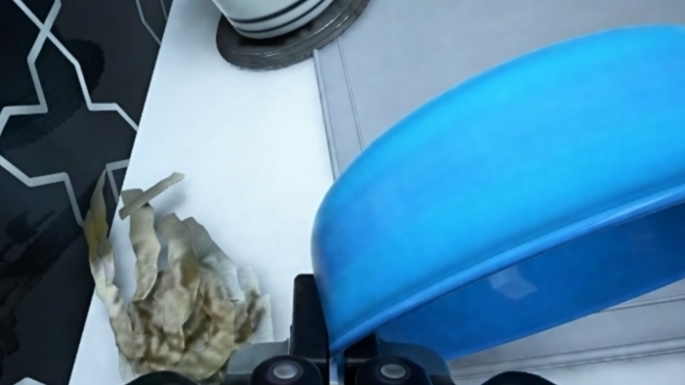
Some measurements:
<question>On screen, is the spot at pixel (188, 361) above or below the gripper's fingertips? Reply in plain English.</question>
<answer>The spot at pixel (188, 361) appears below the gripper's fingertips in the image.</answer>
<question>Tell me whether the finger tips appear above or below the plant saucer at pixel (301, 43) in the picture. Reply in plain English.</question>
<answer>The finger tips appear below the plant saucer at pixel (301, 43) in the picture.</answer>
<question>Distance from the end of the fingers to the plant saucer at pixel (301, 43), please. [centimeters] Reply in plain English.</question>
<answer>Measured from the fingertips, the plant saucer is 31.6 centimetres away.</answer>
